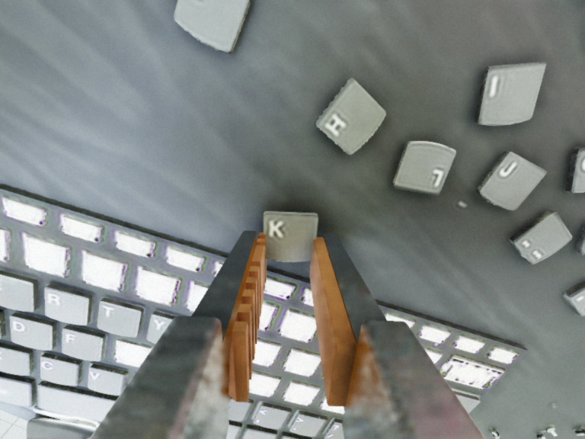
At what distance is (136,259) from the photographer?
85 mm

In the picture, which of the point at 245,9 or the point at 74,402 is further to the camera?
the point at 74,402

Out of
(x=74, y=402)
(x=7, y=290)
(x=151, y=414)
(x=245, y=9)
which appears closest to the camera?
(x=151, y=414)

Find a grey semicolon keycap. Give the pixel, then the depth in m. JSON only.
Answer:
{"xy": [544, 231], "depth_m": 0.082}

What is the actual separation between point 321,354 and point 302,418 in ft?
0.32

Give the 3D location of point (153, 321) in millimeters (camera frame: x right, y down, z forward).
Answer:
(-54, 39, 92)

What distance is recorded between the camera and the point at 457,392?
11.3cm

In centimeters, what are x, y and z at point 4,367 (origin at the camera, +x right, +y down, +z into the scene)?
(-12.1, 6.2, 10.1)

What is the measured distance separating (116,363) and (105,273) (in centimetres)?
4.7

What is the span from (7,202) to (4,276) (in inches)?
1.15

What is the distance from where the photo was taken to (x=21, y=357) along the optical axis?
99 millimetres

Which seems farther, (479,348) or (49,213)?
(479,348)

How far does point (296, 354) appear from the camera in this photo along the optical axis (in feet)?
0.33

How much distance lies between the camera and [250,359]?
0.04 m

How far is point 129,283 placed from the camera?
0.09m

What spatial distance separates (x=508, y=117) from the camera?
6.9 cm

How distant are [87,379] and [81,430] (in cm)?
3.8

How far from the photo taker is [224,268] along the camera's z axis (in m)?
0.05
